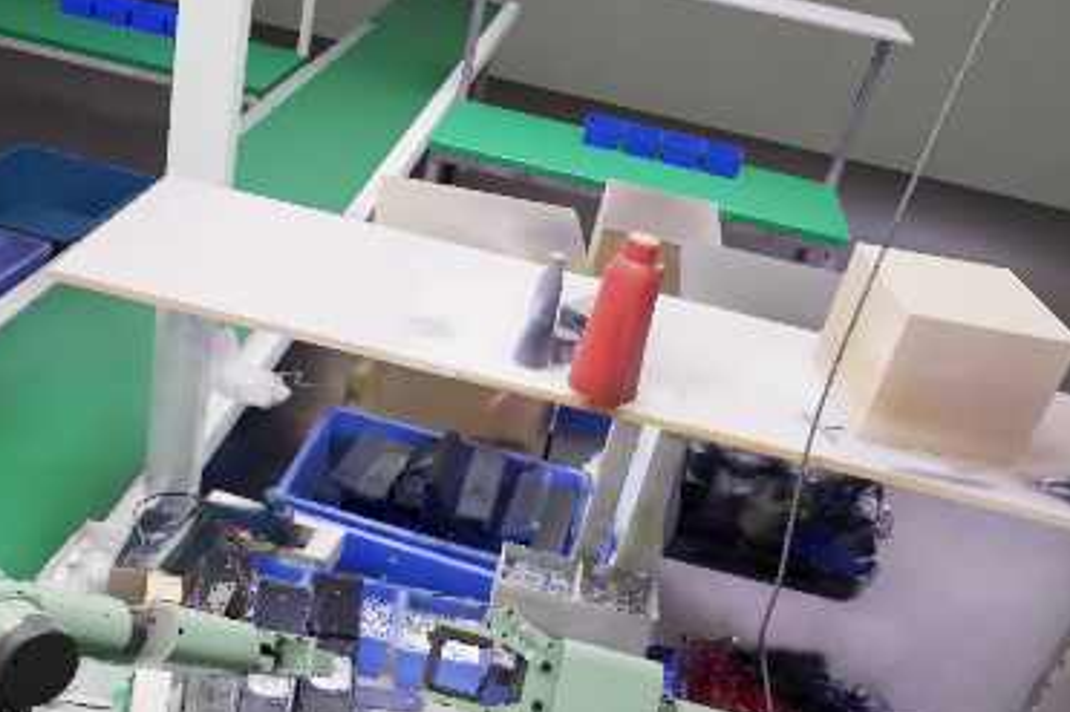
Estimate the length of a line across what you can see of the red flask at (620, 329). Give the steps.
Actual size ≈ 15.6 cm
Opposite edges: (596, 402), (652, 236)
Apparent size = √((652 − 596)² + (402 − 236)²) = 175 px
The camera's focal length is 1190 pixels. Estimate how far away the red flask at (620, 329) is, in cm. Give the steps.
Depth = focal length × actual size ÷ apparent size = 1190 × 15.6 ÷ 175 = 106.1 cm
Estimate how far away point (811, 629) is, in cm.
150.6
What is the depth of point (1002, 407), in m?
1.10
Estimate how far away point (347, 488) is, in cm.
233.0
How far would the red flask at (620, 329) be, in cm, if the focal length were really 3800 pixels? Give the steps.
Depth = focal length × actual size ÷ apparent size = 3800 × 15.6 ÷ 175 = 338.7 cm
